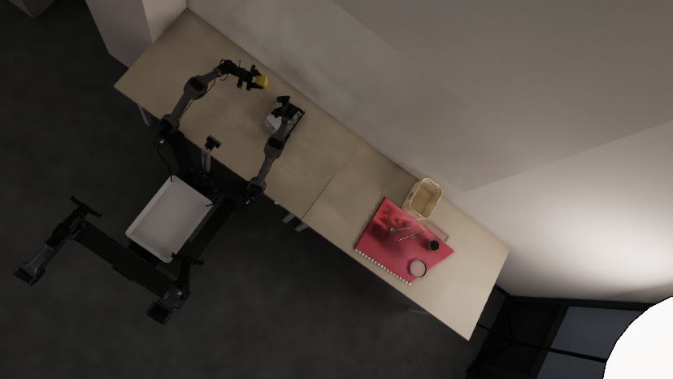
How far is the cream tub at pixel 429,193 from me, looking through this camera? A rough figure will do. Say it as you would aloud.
two hundred ninety-two centimetres
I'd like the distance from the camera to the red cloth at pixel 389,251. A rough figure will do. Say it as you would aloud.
two hundred seventy-five centimetres
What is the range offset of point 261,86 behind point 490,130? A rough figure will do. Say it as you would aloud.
forty-two centimetres
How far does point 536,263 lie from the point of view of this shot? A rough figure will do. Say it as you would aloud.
three hundred one centimetres
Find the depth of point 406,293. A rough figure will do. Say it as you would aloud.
two hundred seventy-four centimetres
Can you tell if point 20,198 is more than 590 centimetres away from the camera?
no
